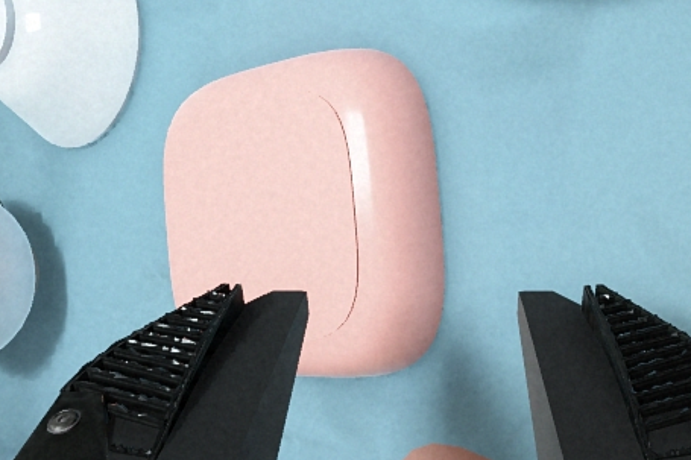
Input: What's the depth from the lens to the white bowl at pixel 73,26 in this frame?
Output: 12.2 inches.
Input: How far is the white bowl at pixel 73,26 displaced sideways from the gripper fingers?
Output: Left 6.4 inches.
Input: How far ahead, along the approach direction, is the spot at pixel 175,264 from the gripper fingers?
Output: 3.4 inches.
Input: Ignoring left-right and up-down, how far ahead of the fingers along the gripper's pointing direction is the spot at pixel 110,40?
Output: 6.7 inches.
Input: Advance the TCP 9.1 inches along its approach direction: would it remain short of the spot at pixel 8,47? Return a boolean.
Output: False
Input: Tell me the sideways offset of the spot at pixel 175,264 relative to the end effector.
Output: Left 4.0 inches.
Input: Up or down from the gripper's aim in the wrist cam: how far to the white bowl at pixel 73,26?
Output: Up 1.4 inches.
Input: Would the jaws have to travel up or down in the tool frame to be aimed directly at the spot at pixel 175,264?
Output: Down.
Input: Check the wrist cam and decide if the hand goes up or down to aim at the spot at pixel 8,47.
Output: Up.
